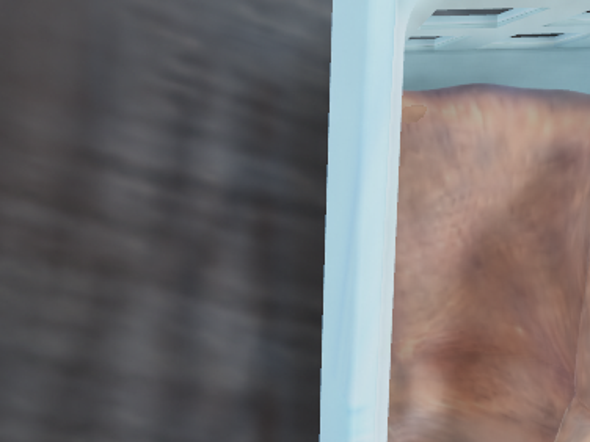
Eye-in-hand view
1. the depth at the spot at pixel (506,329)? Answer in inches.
Its depth is about 5.3 in.
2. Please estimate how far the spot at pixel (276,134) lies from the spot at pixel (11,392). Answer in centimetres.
The distance is about 5.3 cm.
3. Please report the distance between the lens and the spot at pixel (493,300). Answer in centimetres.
I'd estimate 13.3 cm.
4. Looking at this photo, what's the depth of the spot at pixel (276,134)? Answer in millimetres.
Roughly 151 mm from the viewpoint.
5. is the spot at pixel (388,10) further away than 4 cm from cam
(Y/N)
Y
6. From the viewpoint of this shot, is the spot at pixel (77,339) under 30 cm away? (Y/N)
Y
